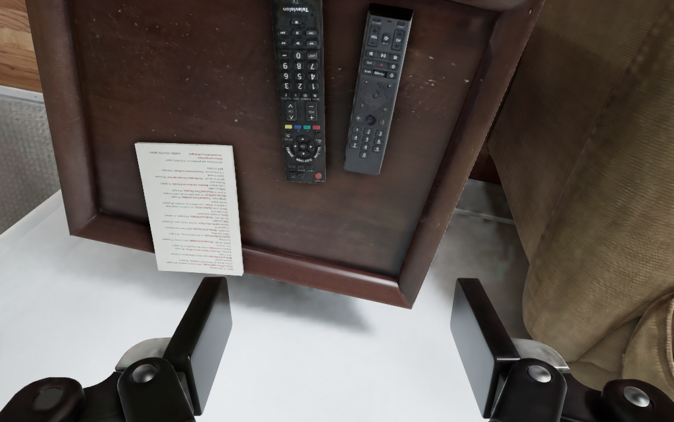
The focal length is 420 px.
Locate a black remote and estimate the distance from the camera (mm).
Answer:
[305, 58], 437 mm

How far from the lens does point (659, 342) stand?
498 millimetres

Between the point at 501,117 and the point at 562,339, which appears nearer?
the point at 562,339

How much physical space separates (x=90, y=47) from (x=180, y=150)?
147 mm

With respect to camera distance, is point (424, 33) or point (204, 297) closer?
point (204, 297)

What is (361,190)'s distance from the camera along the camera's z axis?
0.543m

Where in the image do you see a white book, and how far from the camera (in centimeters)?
(201, 188), 54.7 centimeters

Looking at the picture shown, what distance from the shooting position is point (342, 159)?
522 millimetres

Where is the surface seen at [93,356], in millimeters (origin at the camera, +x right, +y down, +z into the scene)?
(-339, 202, 580)

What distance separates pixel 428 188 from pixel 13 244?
711 mm

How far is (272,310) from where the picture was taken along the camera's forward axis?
0.706 m

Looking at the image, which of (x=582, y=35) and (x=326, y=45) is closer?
(x=326, y=45)

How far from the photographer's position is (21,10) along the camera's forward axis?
43.39 inches

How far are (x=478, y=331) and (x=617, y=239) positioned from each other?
1.638 ft

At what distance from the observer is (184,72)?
48.1 cm

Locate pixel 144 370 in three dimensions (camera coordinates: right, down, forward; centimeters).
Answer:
(-4.4, 3.6, 9.5)

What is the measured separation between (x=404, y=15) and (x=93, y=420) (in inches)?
16.74

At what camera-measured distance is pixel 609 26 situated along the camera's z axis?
2.136 ft

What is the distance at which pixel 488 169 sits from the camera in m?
1.223
